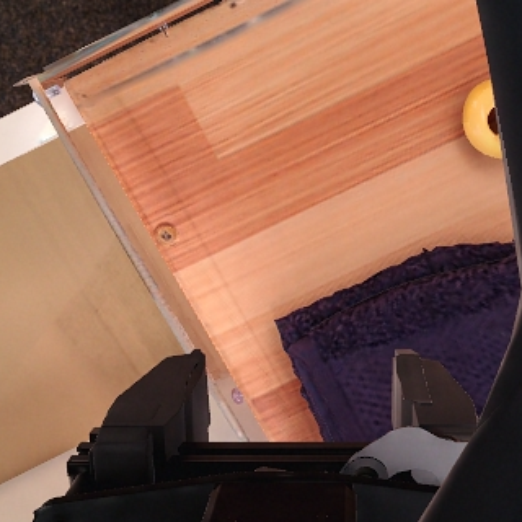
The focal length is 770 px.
Depth to the surface at x=389, y=26, please. Answer in a sentence. Answer: The surface at x=389, y=26 sits 10.4 inches from the camera.
Where does the surface at x=359, y=199 sit relative to the end effector, in its frame, along all three axes? Answer in a sentence. Answer: To bring the fingertips to the surface at x=359, y=199, the gripper must move 0.7 inches right, 1.6 inches up and 3.1 inches forward.
Am I, at my fingertips, closer than 20 inches to the surface at x=12, y=219? (Y/N) Answer: Y.
